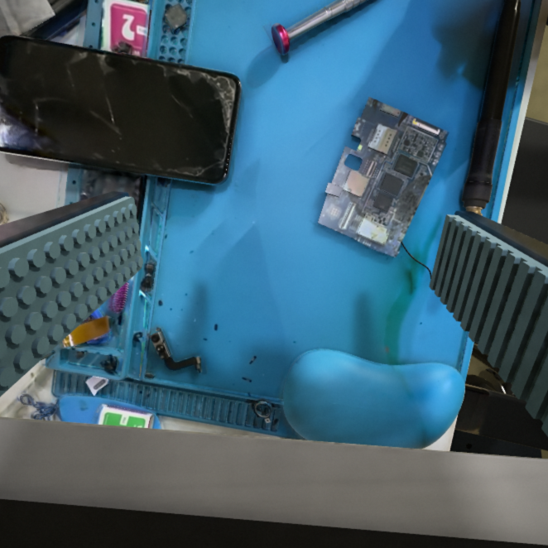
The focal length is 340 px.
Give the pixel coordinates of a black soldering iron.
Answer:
(502, 52)

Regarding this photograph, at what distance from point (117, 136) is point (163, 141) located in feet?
0.102

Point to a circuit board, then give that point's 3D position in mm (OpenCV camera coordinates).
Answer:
(375, 191), at (71, -58, 234)

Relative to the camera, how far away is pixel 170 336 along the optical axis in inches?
9.99

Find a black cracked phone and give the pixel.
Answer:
(50, 114)

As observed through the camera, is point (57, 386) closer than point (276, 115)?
No

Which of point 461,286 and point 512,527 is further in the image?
point 461,286

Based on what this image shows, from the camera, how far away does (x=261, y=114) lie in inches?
9.36

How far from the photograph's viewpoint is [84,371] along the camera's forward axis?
250mm

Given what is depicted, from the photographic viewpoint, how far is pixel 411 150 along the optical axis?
23.1 cm

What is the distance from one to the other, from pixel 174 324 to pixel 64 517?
24.5cm

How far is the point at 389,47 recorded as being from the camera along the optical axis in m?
0.230

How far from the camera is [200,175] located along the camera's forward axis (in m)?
0.225

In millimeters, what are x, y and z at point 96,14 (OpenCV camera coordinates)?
(-121, -176, 230)

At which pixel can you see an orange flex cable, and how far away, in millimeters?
[99, 328], 251 millimeters

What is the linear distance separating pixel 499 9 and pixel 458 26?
0.096ft

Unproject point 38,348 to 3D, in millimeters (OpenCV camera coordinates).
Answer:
(-42, 13, 62)

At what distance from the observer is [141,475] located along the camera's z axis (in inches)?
0.83

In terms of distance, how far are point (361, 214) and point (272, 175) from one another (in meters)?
0.069

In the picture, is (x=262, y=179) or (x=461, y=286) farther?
(x=262, y=179)

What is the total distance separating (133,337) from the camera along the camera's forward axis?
25.2 cm
